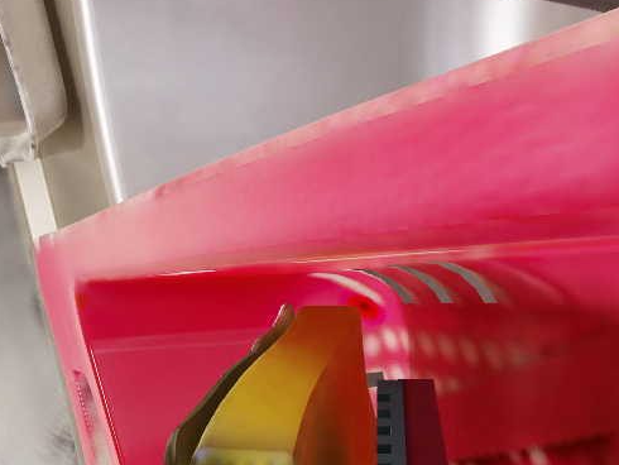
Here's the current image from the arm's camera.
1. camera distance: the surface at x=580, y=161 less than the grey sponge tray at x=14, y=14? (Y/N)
Y
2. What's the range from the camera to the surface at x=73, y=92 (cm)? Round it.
25 centimeters
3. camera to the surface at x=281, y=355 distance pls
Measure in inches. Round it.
5 inches
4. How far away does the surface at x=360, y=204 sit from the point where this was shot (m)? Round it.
0.07 meters
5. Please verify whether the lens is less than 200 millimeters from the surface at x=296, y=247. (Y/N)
Y
